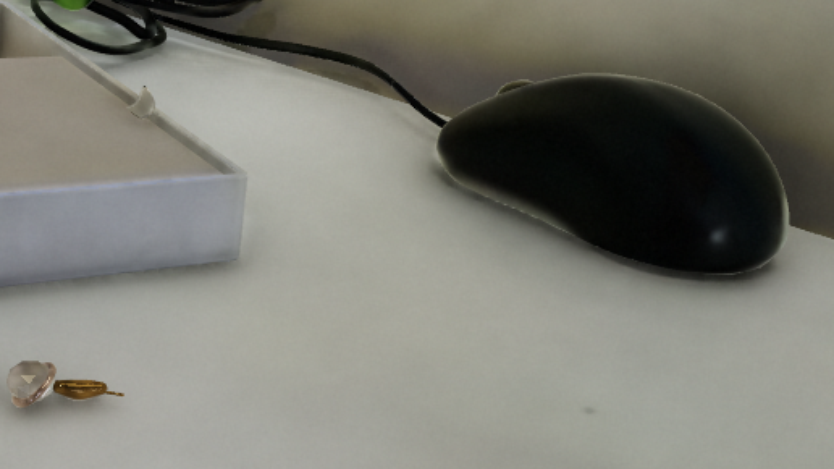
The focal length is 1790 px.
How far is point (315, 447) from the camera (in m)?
0.38
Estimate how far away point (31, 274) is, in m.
0.43
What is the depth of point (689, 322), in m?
0.48
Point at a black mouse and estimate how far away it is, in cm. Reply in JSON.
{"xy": [566, 170], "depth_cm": 51.3}
